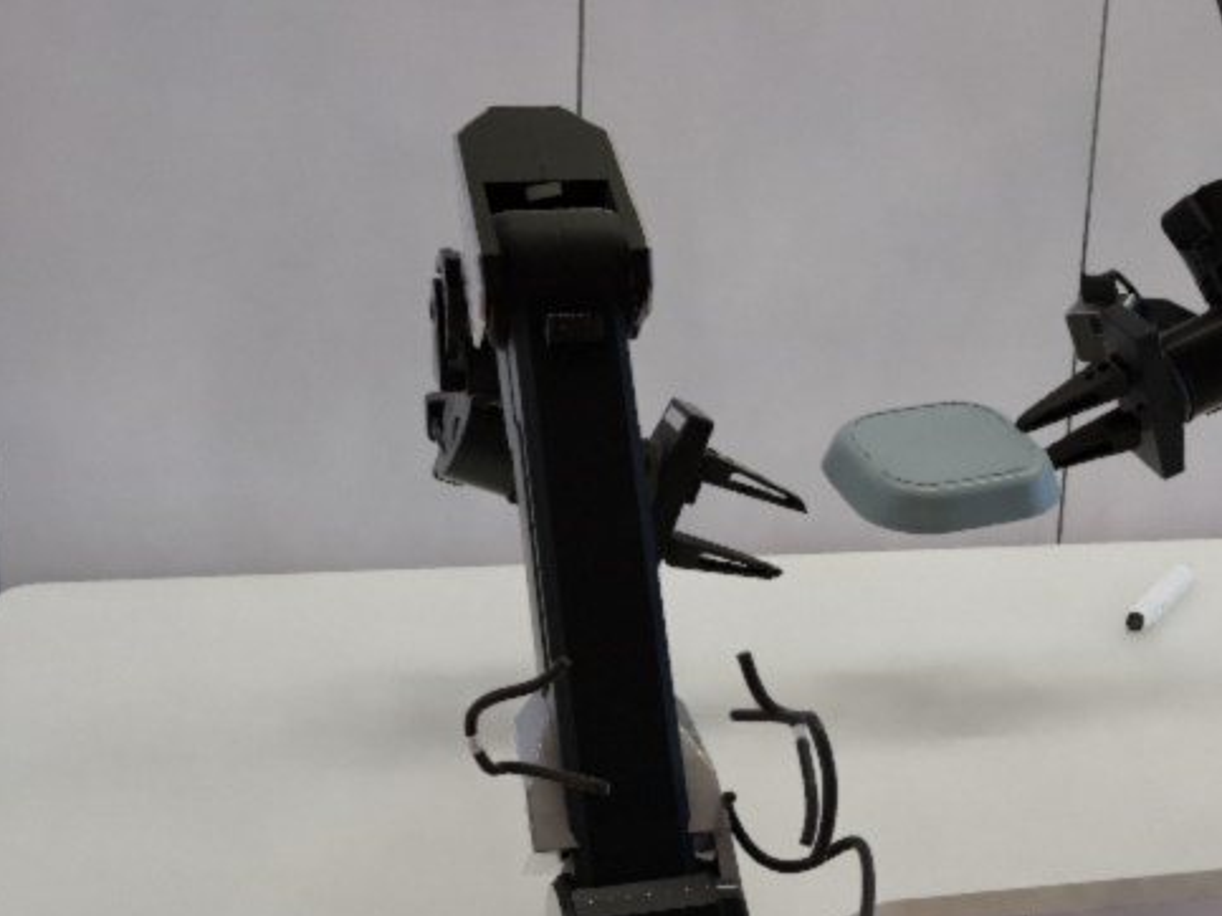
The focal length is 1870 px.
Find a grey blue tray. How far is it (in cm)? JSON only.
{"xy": [937, 474], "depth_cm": 108.6}
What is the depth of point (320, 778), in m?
0.990
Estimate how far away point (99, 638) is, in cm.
118.3
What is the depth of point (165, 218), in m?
1.259
